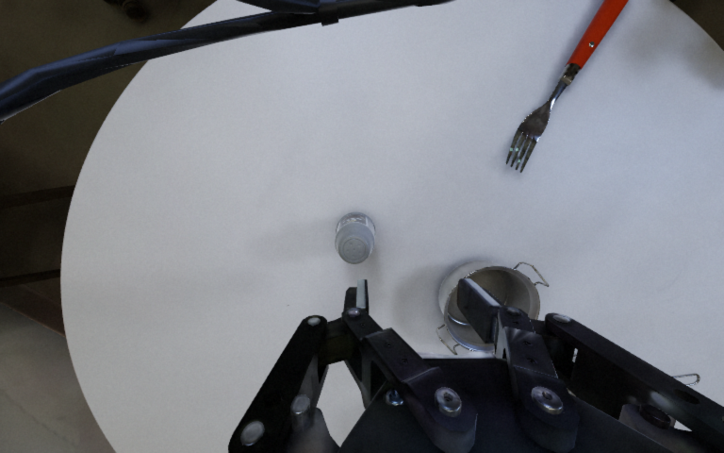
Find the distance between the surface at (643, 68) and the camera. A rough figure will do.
24 centimeters.

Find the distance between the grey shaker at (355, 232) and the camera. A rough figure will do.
20 centimeters.

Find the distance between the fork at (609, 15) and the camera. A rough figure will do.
22 centimeters.

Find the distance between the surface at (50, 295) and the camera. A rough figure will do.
108 centimeters.

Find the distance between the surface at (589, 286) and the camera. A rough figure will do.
29 centimeters.

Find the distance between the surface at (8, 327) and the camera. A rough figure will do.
93 centimeters.

